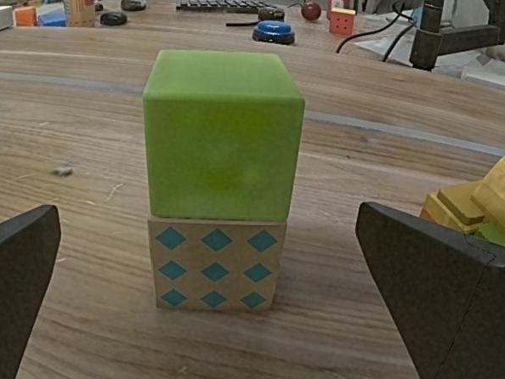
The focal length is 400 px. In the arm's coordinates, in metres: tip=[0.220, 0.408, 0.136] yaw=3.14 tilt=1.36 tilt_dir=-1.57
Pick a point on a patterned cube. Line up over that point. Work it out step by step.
Patterned cube: pixel (224, 272)
Spot straight below the gripper: (203, 370)
Offset right in the picture ≈ 0.010 m
Offset up in the picture ≈ 0.032 m
Picture right, in the arm's axes = (cos(yaw), sin(yaw)) = (cos(3.14), sin(3.14)) = (-1.000, 0.002)
Picture up, in the arm's axes = (-sin(yaw), cos(yaw)) = (-0.002, -1.000)
Move = offset right · picture right + offset up · picture up = 0.010 · (-1.000, 0.002) + 0.032 · (-0.002, -1.000) = (-0.010, -0.032) m
Target = tip + move = (0.220, 0.408) + (-0.010, -0.032) = (0.210, 0.376) m
Distance to move = √((-0.010)² + (-0.032)²) = 0.034 m
Already lined up (within 0.02 m)? 0.034 ≥ 0.02, so no
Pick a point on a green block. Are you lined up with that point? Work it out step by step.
Green block: pixel (217, 128)
Spot straight below the gripper: (203, 370)
Offset right in the picture ≈ 0.004 m
Offset up in the picture ≈ 0.034 m
Picture right, in the arm's axes = (cos(yaw), sin(yaw)) = (cos(3.14), sin(3.14)) = (-1.000, 0.002)
Picture up, in the arm's axes = (-sin(yaw), cos(yaw)) = (-0.002, -1.000)
Move = offset right · picture right + offset up · picture up = 0.004 · (-1.000, 0.002) + 0.034 · (-0.002, -1.000) = (-0.004, -0.034) m
Target = tip + move = (0.220, 0.408) + (-0.004, -0.034) = (0.216, 0.374) m
Distance to move = √((-0.004)² + (-0.034)²) = 0.034 m
Lined up (within 0.02 m)? 0.034 ≥ 0.02, so no
